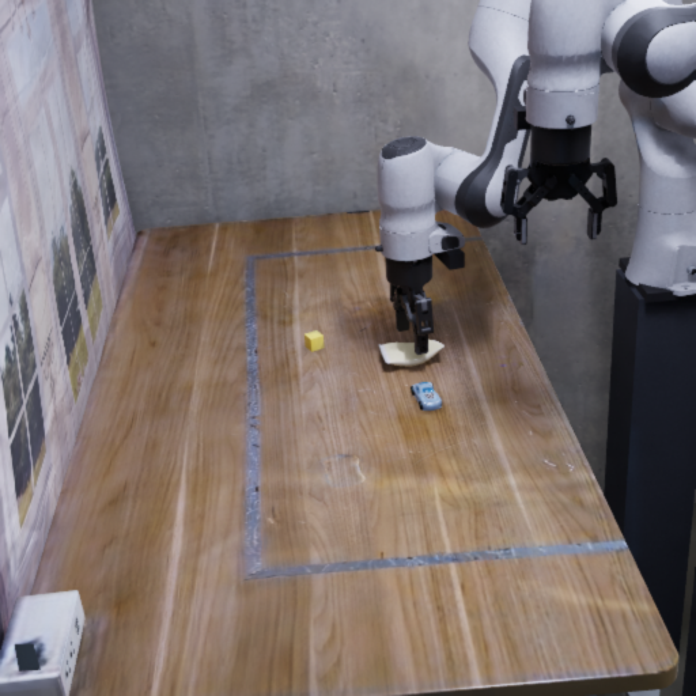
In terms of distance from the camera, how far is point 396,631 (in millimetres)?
1239

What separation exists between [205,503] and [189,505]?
0.073 feet

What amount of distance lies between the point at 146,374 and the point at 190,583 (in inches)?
22.52

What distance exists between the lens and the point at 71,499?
151.6 centimetres

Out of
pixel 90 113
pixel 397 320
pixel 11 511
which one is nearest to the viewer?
pixel 11 511

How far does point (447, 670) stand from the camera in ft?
3.87

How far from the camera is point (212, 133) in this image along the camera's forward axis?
7.825 ft

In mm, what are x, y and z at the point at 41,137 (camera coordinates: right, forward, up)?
(-433, 1548, 297)

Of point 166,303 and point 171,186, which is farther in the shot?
point 171,186

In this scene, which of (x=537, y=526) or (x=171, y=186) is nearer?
(x=537, y=526)

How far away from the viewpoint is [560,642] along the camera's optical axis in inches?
47.55

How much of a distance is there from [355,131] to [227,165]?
0.956ft

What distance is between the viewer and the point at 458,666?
1184 millimetres

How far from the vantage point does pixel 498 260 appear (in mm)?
2547

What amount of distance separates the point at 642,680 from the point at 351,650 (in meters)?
0.31

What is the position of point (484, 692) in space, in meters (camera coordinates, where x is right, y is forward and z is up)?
(0.144, 1.158, -0.364)

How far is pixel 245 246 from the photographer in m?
2.33
